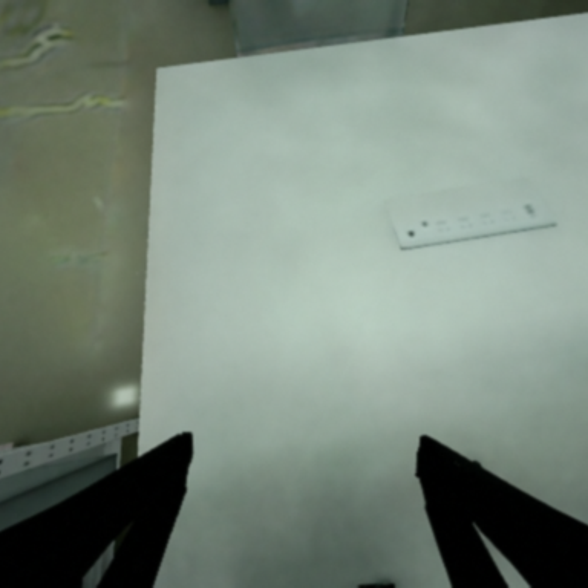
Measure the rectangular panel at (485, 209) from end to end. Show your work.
Real size ≈ 29.6 cm
Edges: (392, 224), (543, 200)
Apparent size = √((543 - 392)² + (224 - 200)²) = 153 px
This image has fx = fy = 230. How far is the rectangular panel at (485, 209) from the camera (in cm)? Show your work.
Depth = focal length × real size / apparent size = 230 × 29.6 / 153 = 44.5 cm
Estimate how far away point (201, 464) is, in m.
0.321
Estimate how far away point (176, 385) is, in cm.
35.5
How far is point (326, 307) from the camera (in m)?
0.390
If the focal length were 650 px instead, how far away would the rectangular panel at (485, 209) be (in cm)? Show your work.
Depth = focal length × real size / apparent size = 650 × 29.6 / 153 = 125.8 cm
